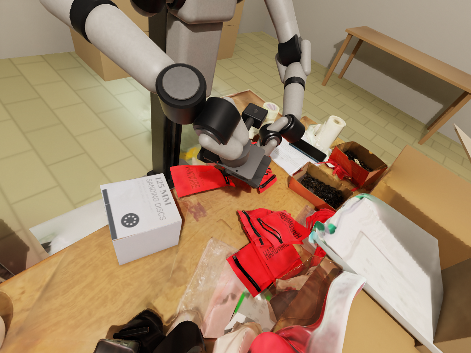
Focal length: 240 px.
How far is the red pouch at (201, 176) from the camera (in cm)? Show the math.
Real size ≈ 15.6 cm
Edge pixels: (173, 182), (222, 172)
Size in the image = sqrt((222 - 173)^2 + (182 - 172)^2) = 50 px
Depth = focal length * real size / size in the image = 240 * 15.6 / 50 = 74.9 cm
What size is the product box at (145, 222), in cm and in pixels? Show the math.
Real size ≈ 20.0 cm
Edge pixels: (135, 178), (152, 253)
Size in the image = sqrt((152 - 135)^2 + (253 - 178)^2) = 77 px
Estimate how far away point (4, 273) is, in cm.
100.7
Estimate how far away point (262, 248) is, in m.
0.666
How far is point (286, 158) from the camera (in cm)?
101.6
